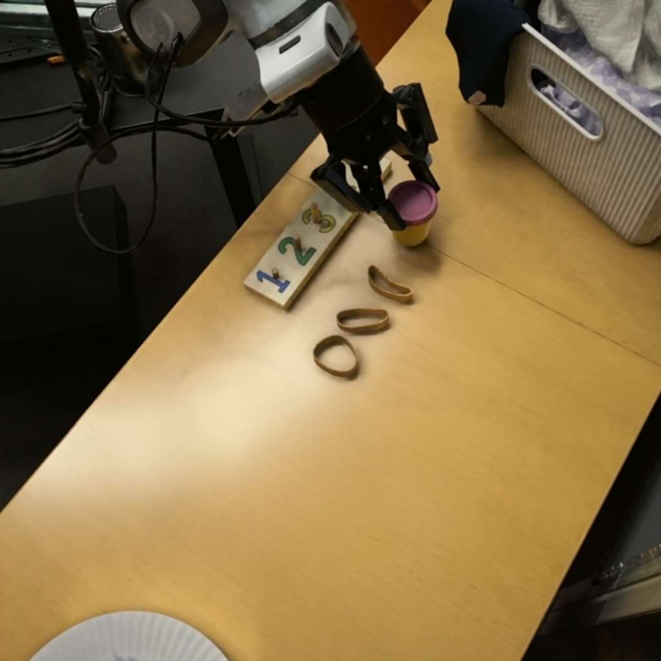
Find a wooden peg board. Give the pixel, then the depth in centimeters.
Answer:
[302,252], 75.0 centimeters

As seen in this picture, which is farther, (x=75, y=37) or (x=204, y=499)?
(x=75, y=37)

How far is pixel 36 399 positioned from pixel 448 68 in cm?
113.3

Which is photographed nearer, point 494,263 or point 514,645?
point 514,645

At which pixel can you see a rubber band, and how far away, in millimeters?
(376, 270), 738 millimeters

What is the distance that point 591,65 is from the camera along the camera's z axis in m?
0.725

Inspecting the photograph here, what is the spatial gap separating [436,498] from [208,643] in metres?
0.233

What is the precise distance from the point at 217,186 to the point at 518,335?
1.197 meters

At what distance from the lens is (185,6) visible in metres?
0.575

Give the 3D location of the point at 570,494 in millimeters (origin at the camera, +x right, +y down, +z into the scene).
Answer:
(216, 147, 634)

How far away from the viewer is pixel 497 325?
2.333ft

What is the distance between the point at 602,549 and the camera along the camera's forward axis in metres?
1.285

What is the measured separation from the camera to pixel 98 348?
5.167 ft

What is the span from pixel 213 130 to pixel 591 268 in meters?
0.752

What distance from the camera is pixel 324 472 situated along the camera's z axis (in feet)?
2.164

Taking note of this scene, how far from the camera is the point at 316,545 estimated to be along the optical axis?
631mm

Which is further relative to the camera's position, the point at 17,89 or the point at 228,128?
the point at 17,89

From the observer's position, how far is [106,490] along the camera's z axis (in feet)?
2.190

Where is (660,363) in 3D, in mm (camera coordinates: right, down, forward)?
(319, 32, 681)
